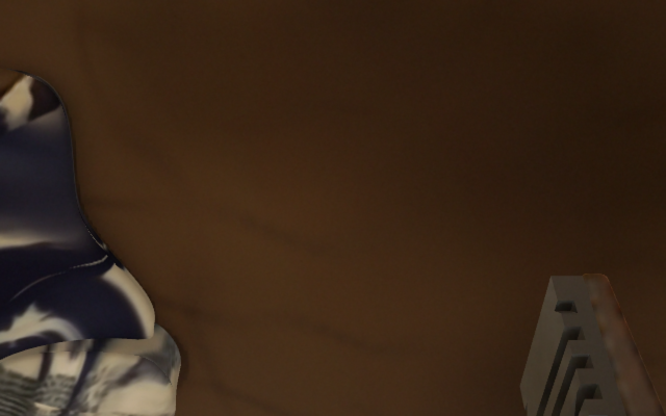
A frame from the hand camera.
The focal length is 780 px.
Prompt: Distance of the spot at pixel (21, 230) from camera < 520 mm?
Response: Yes

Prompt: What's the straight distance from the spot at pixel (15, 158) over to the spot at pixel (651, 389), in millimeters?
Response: 222 mm

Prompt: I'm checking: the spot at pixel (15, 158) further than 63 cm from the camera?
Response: No

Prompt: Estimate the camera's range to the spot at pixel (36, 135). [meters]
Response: 0.253 m

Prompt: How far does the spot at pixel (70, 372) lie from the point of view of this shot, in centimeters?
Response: 30.6 cm

